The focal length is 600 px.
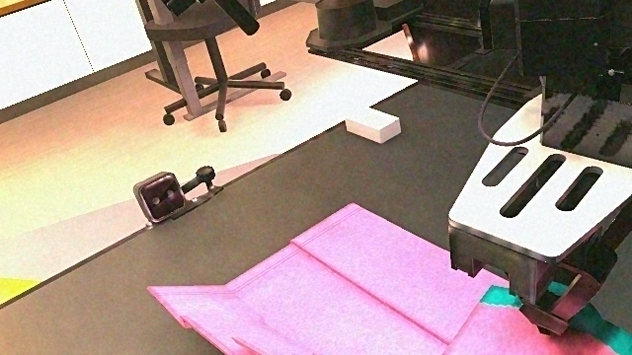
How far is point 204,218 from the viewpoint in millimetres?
685

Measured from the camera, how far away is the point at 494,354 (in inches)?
12.82

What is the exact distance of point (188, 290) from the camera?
1.737 ft

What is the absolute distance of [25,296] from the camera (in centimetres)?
62.8

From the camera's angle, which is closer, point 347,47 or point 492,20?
point 492,20

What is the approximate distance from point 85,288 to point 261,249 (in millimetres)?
187

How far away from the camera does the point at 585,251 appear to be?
0.240 m

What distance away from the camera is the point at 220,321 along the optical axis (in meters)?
0.476

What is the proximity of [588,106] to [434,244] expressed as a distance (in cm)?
34.6

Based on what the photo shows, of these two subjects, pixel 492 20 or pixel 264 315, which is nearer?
pixel 492 20

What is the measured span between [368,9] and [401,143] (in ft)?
1.247

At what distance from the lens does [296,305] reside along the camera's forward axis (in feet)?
1.710

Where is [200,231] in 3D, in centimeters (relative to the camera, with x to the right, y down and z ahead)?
(-12.8, 6.0, 66.4)

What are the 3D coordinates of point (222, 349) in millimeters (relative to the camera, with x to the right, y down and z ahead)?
(-65, 121, 419)

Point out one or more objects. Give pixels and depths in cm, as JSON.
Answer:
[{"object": "white box", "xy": [367, 128], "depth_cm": 75.5}]

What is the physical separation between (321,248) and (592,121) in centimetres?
37.3

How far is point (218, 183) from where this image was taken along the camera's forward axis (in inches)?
65.56

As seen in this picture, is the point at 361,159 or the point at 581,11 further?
the point at 361,159
